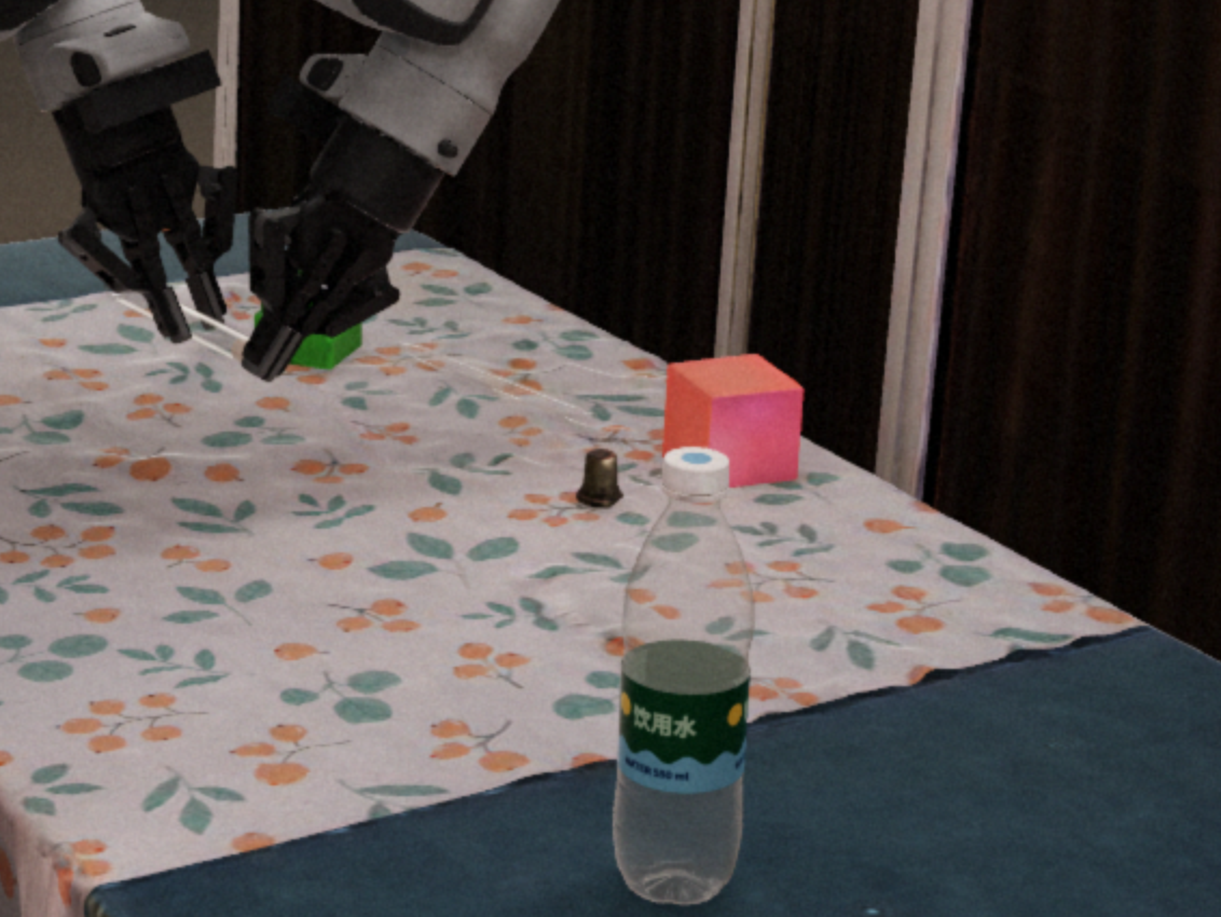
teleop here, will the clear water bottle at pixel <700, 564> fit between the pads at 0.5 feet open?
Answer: Yes
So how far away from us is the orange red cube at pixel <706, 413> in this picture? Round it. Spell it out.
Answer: Seven feet
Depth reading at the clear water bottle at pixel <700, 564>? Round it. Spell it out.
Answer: Five feet
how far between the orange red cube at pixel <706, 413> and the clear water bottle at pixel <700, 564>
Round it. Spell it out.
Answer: Two feet
